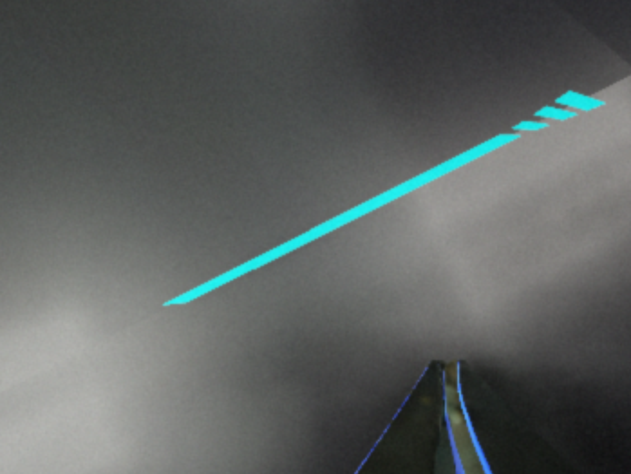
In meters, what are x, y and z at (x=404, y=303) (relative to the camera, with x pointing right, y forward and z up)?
(0.014, 0.099, -0.011)

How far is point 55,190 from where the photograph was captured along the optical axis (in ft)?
0.359

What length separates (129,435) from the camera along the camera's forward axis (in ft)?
0.317

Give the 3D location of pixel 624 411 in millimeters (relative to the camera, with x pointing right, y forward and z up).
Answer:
(49, 92, -28)

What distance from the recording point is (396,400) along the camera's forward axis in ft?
0.311

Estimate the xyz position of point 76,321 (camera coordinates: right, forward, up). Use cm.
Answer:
(-3.6, 10.2, -1.3)

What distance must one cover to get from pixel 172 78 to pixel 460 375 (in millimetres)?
72

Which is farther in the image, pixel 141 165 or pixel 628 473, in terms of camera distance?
pixel 141 165

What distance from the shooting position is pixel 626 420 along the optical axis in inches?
3.59

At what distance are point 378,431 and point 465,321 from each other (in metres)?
0.022

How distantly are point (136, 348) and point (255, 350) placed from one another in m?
0.018

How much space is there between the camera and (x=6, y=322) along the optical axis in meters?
0.103

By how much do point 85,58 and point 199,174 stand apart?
0.030 m

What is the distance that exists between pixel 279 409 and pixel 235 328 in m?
0.014

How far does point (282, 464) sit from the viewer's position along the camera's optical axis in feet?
0.307

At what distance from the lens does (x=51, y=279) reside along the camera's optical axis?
105mm

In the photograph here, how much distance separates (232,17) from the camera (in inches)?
4.62

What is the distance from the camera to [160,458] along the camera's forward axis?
0.095m

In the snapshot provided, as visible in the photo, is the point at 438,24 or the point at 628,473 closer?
the point at 628,473

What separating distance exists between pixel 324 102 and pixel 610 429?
0.239 ft
